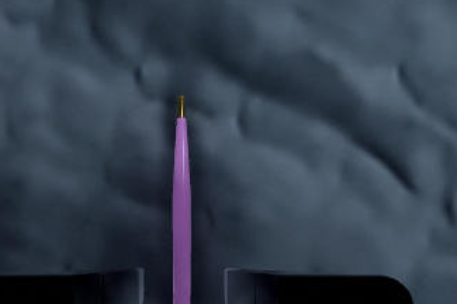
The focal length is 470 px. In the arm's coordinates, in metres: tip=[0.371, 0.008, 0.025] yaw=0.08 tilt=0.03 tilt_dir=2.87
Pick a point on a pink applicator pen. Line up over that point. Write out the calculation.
Pink applicator pen: pixel (179, 206)
Where the gripper would land: (186, 260)
Error right in the picture ≈ -0.003 m
Error up in the picture ≈ 0.022 m
Picture right, in the arm's axes = (cos(yaw), sin(yaw)) = (cos(0.08), sin(0.08)) = (0.997, 0.080)
Picture up, in the arm's axes = (-sin(yaw), cos(yaw)) = (-0.080, 0.997)
Move = error right · picture right + error up · picture up = -0.003 · (0.997, 0.080) + 0.022 · (-0.080, 0.997) = (-0.005, 0.022) m
Target = tip + move = (0.371, 0.008) + (-0.005, 0.022) = (0.366, 0.030) m
Distance to move = √((-0.005)² + 0.022²) = 0.023 m
Lined up already (within 0.02 m)? 0.023 ≥ 0.02, so no
